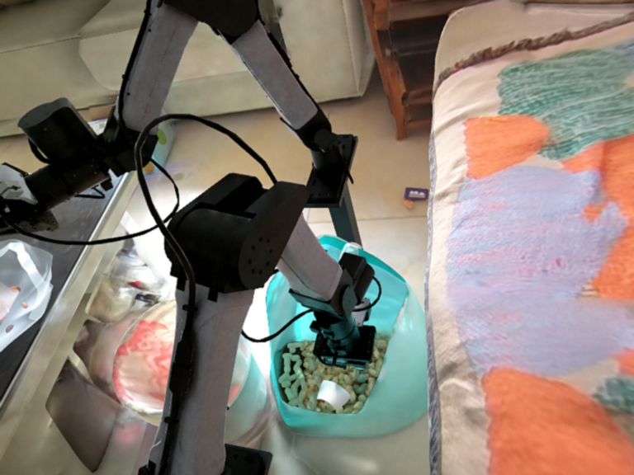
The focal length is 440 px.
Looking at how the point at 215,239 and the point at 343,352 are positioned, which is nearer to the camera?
the point at 215,239

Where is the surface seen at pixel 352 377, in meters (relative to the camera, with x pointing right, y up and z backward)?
(0.076, -0.295, -0.931)

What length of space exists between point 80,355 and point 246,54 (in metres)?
0.667

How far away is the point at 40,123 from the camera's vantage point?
22.90 inches

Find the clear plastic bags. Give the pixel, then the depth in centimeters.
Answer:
[146, 291], 109.4 centimeters

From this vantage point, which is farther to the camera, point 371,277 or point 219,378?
point 371,277

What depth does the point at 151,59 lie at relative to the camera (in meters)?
0.611

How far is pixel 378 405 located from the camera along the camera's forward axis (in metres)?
0.718

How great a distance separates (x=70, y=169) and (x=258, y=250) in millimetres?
405

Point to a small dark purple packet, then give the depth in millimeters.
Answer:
[409, 193], 1290 millimeters

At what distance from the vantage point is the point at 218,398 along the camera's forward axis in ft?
1.403

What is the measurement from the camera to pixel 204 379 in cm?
40.6

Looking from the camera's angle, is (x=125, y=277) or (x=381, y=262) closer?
(x=381, y=262)

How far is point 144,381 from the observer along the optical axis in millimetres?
877

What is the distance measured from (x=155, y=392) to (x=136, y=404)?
12.6 cm

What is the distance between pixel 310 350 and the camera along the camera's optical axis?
3.284ft

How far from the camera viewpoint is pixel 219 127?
0.449m

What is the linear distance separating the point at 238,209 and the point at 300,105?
36.6cm

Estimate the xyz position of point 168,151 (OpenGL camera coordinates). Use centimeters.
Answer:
(-58.9, 34.3, -176.0)
